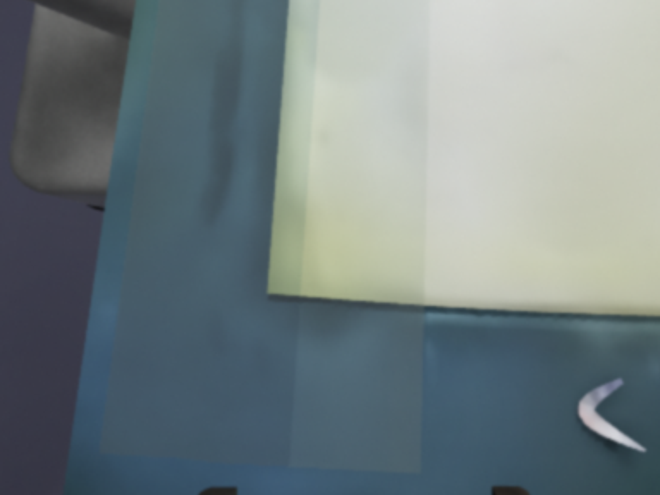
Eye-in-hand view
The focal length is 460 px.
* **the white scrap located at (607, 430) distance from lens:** 15.7 cm
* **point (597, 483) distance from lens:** 15.9 cm
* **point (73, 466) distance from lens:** 18.3 cm
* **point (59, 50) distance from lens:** 71.9 cm
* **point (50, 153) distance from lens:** 71.1 cm
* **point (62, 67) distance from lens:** 71.7 cm
